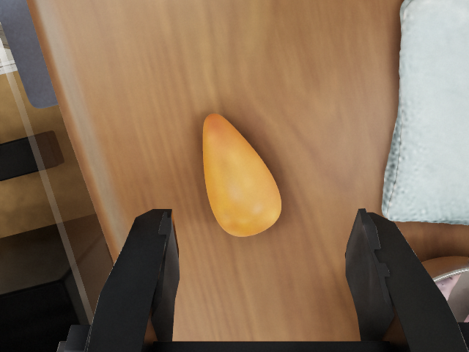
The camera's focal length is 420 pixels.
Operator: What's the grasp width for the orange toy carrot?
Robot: 28 mm
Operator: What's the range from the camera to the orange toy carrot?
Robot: 176 mm
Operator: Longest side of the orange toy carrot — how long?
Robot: 56 mm
